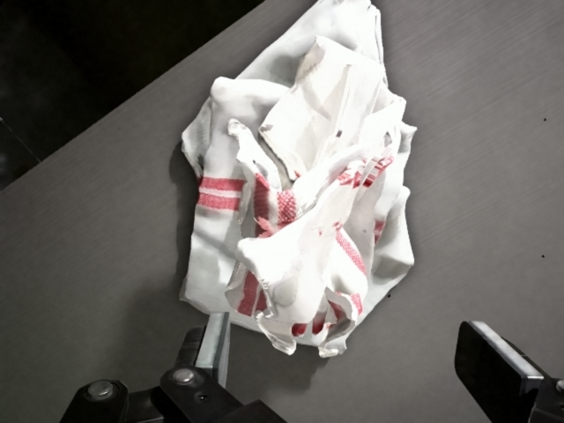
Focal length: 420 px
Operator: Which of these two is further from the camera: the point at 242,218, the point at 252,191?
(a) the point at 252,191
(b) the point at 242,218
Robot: b
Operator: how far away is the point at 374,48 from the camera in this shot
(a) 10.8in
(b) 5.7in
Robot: a
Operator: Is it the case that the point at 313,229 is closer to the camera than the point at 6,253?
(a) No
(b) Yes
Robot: b
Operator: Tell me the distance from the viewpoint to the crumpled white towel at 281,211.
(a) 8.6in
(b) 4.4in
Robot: a
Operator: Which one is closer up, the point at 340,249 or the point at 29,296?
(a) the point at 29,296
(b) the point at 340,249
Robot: b
